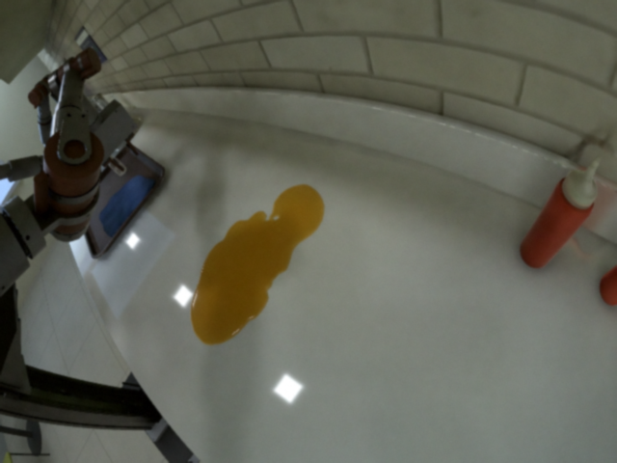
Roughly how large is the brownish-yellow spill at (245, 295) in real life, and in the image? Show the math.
Real size ≈ 7.4 cm
Opposite edges: (234, 321), (254, 277)
Size in the image = √((254 - 234)² + (321 - 277)²) = 48 px
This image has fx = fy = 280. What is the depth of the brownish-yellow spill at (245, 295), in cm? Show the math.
Distance from the camera = focal length × real size / size in the image = 280 × 7.4 / 48 = 43.2 cm
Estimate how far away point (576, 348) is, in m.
0.229
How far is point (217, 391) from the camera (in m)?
0.352
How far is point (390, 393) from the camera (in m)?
0.293
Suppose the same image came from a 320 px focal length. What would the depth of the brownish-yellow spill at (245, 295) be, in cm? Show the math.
Distance from the camera = focal length × real size / size in the image = 320 × 7.4 / 48 = 49.3 cm
